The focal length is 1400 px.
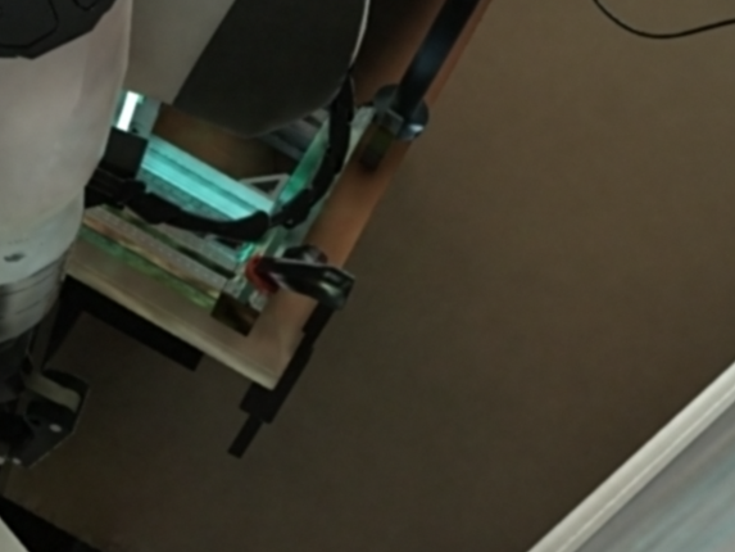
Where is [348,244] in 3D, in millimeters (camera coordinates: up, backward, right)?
(29, -1318, -19)

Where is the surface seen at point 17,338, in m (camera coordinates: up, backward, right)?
(-0.025, -0.573, -0.146)

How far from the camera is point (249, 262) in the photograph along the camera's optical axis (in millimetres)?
1209

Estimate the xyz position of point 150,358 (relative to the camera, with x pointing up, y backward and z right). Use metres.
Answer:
(-0.125, -2.109, -0.330)

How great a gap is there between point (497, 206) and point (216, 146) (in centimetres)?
124.7

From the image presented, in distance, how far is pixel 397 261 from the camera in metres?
2.375

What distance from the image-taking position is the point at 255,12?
509 millimetres

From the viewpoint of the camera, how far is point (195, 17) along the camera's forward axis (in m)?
0.509

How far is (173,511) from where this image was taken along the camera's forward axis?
1.985m

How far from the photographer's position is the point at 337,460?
212.7cm

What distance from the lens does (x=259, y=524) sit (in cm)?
202.2

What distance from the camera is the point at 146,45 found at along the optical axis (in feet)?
1.690

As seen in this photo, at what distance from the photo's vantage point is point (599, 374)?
2.392 m
